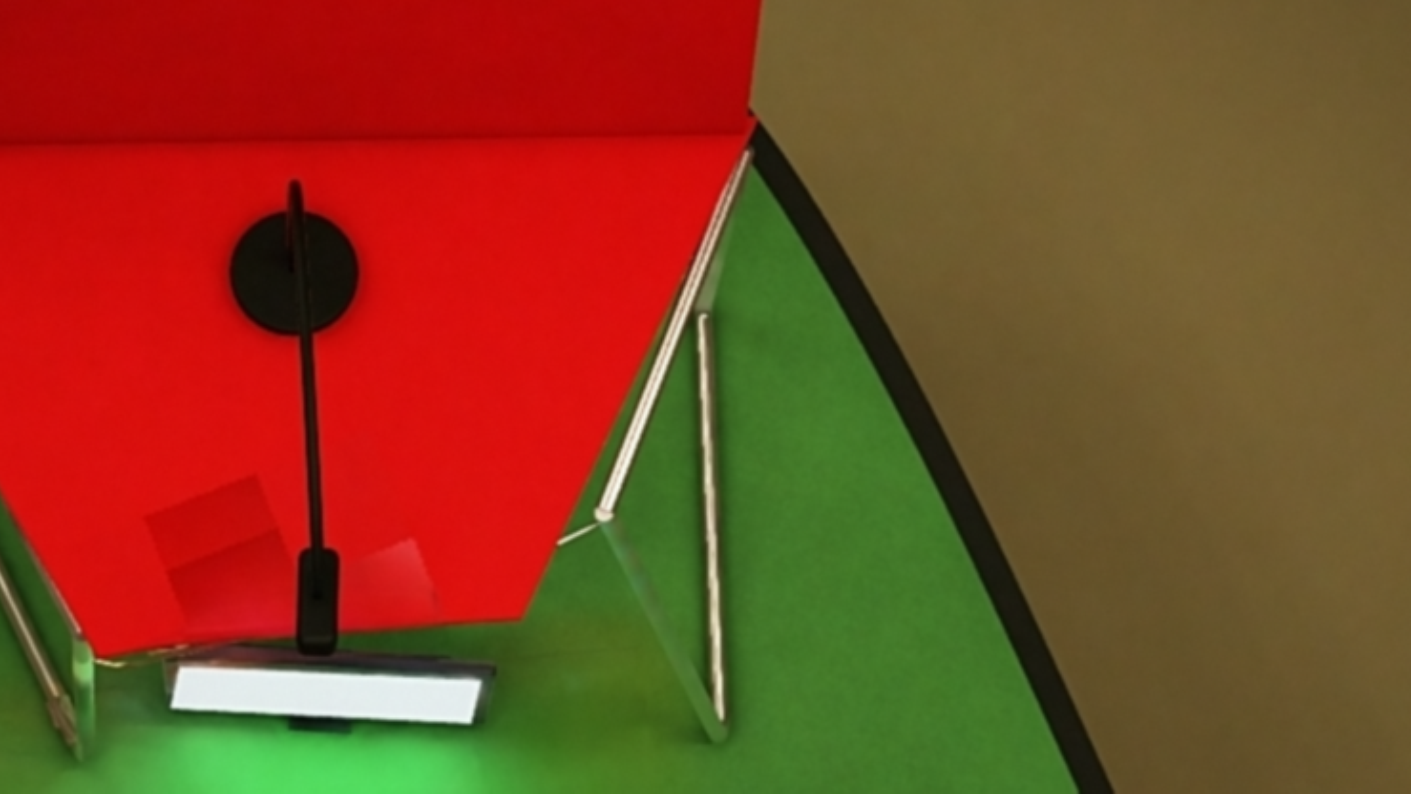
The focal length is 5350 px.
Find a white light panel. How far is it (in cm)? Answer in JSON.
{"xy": [312, 707], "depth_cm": 446.3}
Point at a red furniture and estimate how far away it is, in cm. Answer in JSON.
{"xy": [203, 361], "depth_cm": 412.3}
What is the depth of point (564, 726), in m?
4.516
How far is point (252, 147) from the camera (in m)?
4.178
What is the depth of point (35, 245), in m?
4.142
